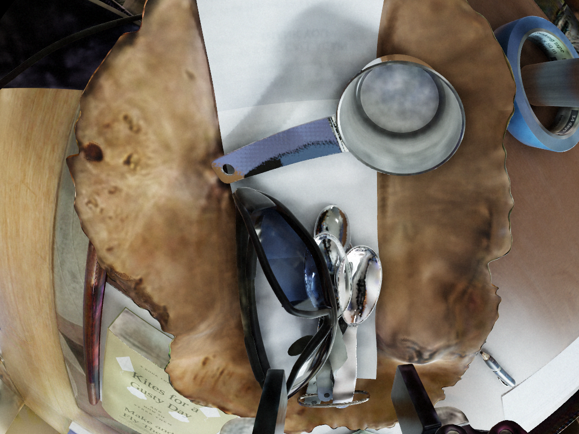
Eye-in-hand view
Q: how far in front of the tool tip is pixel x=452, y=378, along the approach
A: 45 mm
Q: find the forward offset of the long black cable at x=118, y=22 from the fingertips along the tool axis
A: 106 mm
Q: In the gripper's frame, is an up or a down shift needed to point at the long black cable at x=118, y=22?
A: up
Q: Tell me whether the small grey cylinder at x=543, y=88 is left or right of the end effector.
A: right
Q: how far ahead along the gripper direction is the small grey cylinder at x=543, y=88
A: 31 mm
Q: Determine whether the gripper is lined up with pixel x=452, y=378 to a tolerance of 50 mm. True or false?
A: false
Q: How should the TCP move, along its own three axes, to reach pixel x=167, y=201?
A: 90 mm left, 77 mm up, 38 mm forward
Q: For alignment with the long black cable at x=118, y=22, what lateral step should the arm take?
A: 208 mm left
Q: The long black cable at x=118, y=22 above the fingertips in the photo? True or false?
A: true
